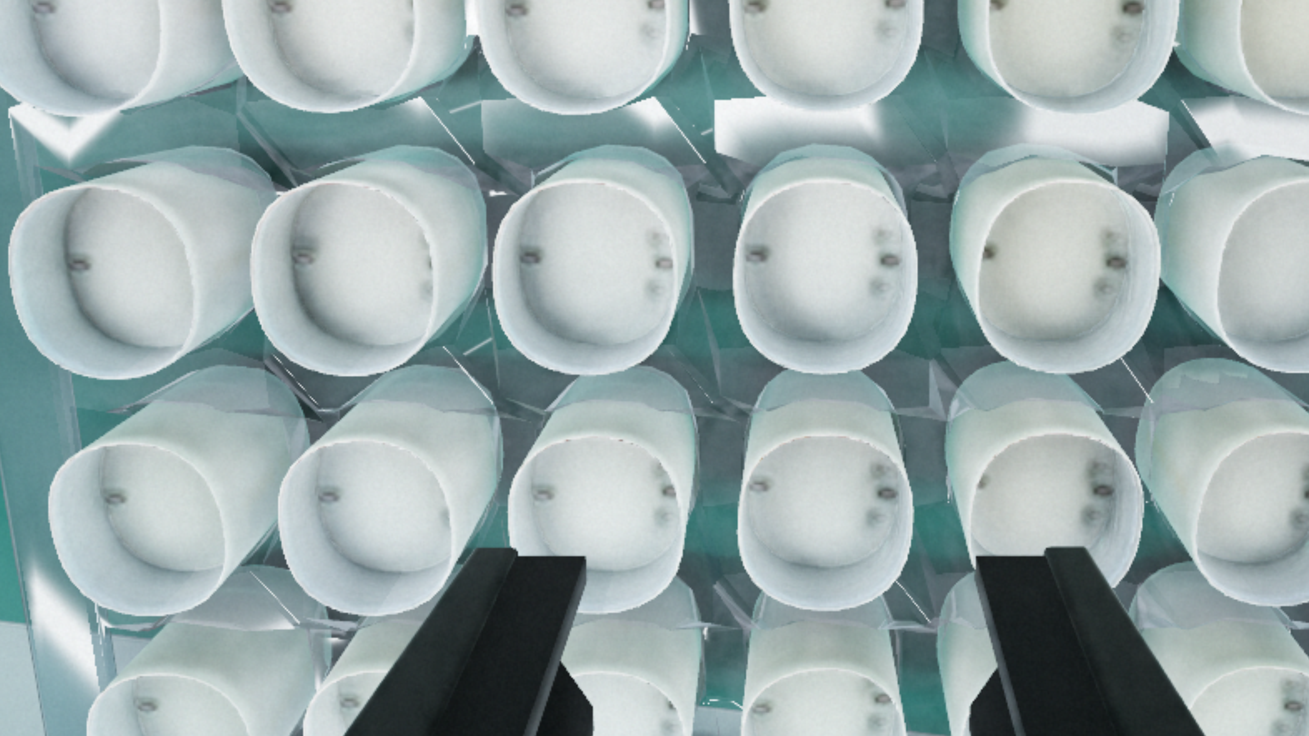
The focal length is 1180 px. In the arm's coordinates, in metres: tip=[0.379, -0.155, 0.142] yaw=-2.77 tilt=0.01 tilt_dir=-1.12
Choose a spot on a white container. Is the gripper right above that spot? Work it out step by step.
White container: pixel (843, 553)
Going straight down, the gripper lands at: (787, 438)
Error right in the picture ≈ 0.010 m
Error up in the picture ≈ -0.025 m
Picture right, in the arm's axes = (cos(yaw), sin(yaw)) = (cos(-2.77), sin(-2.77)) = (-0.932, -0.363)
Picture up, in the arm's axes = (-sin(yaw), cos(yaw)) = (0.363, -0.932)
Move = error right · picture right + error up · picture up = 0.010 · (-0.932, -0.363) + (-0.025) · (0.363, -0.932) = (-0.018, 0.020) m
Target = tip + move = (0.379, -0.155) + (-0.018, 0.020) = (0.361, -0.135) m
Length of the move = √((-0.018)² + 0.020²) = 0.027 m
Lined up (within 0.02 m)? 0.027 ≥ 0.02, so no
